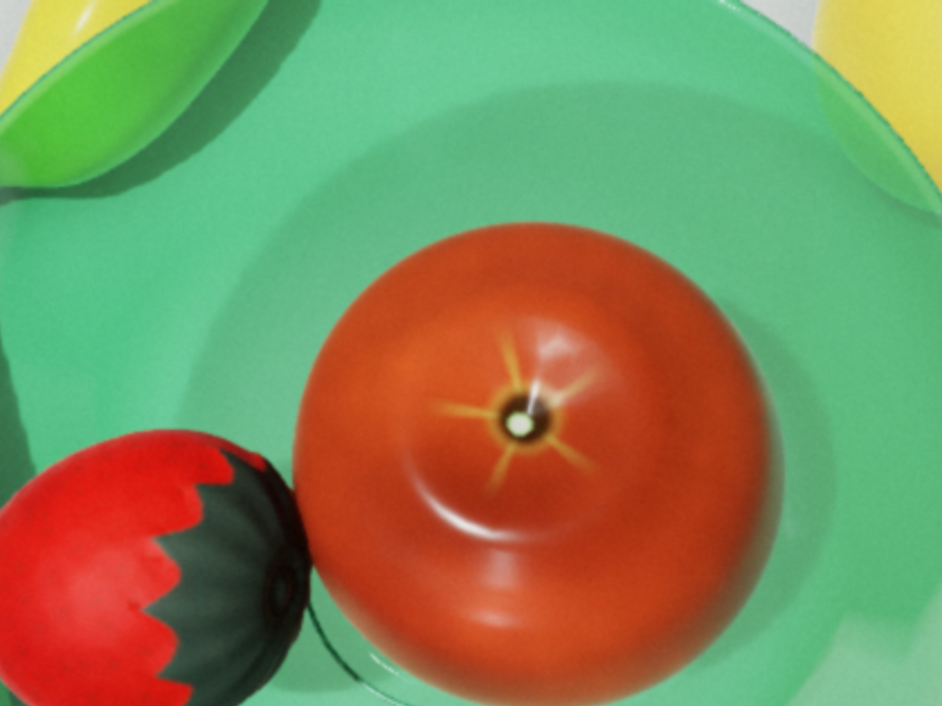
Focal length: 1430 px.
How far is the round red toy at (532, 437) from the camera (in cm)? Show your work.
Actual size ≈ 6.9 cm
Edge pixels: (476, 227), (603, 705)
Size in the image = √((603 - 476)² + (705 - 227)²) = 495 px
Distance = focal length × actual size / size in the image = 1430 × 6.9 / 495 = 19.9 cm
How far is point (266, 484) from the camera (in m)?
0.197
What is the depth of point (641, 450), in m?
0.184
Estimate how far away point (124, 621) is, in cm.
18.2
